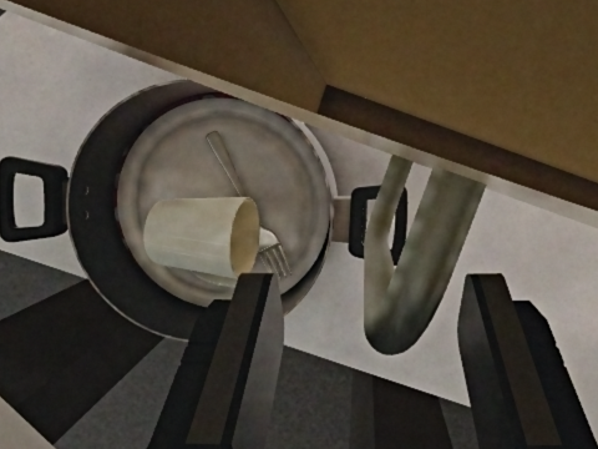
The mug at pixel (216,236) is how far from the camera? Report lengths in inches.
17.7 in
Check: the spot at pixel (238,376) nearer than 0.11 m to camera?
Yes
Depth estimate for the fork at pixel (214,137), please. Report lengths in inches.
20.2 in
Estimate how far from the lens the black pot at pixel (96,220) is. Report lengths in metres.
0.517 m
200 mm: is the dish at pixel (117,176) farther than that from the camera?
Yes
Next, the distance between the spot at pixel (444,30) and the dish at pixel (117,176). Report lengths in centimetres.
52.1 cm
